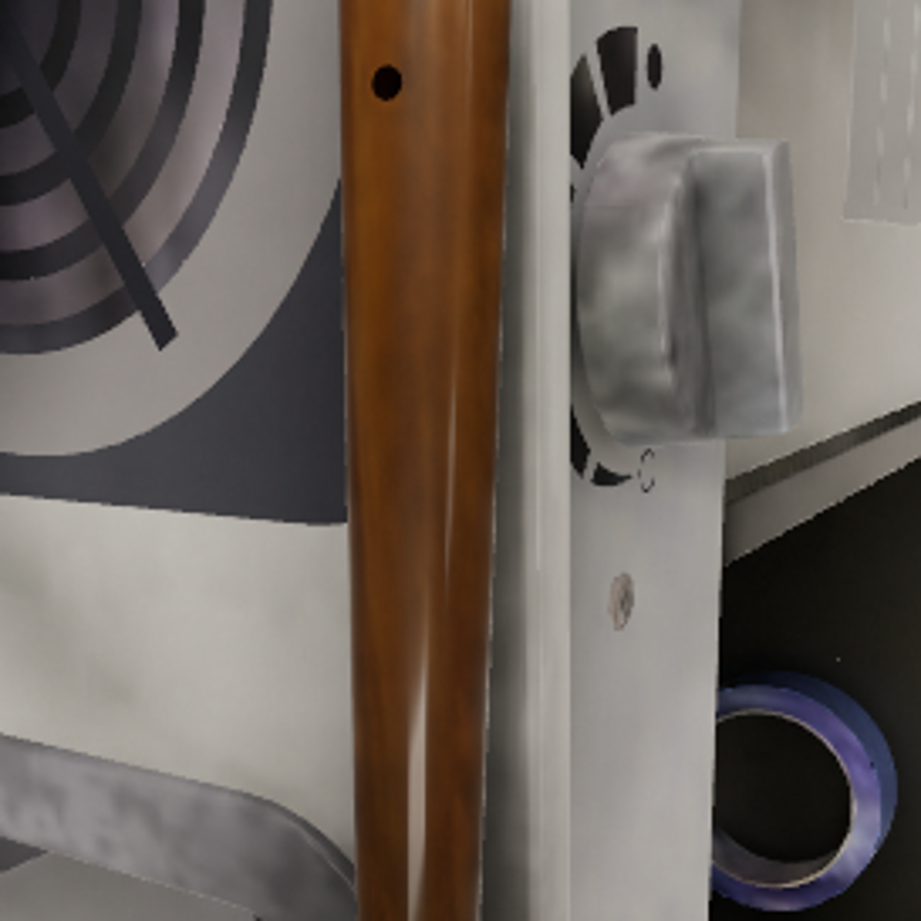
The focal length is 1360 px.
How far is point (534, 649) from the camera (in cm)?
15.1
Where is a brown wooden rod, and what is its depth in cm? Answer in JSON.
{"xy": [393, 82], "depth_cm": 12.6}
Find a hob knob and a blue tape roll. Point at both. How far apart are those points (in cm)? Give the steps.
Hob knob: at (656, 352), depth ≈ 17.5 cm
Blue tape roll: at (760, 696), depth ≈ 57.6 cm
Gap across the image ≈ 13.5 cm
Depth gap = 57.6 − 17.5 = 40.1 cm
Straight-line distance = √(gap across the image² + depth gap²) = √(13.5² + 40.1²) = 42.3 cm
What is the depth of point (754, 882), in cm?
59.8
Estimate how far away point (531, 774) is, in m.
0.154
